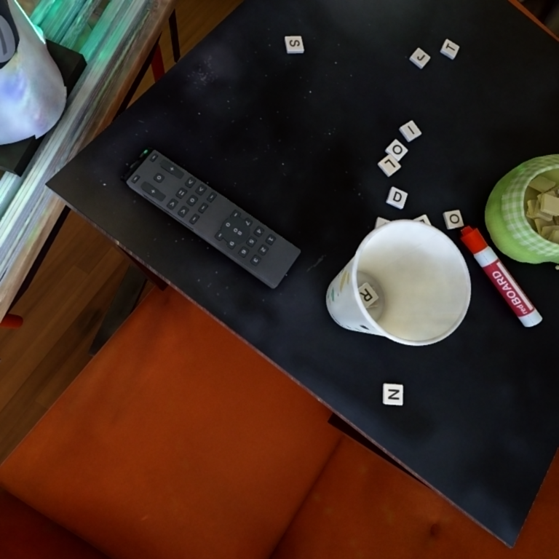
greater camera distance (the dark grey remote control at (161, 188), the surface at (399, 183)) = the surface at (399, 183)
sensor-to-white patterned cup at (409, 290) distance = 32.2 cm
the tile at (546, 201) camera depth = 36.4 cm
